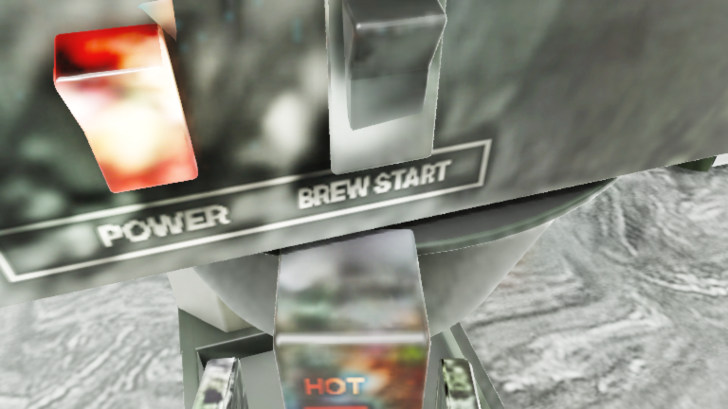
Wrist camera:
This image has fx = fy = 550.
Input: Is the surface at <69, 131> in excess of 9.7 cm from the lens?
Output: no
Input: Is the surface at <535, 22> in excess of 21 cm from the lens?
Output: no
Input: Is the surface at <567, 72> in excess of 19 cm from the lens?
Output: no
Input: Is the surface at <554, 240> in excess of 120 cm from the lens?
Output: no
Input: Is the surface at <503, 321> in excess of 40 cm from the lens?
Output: yes
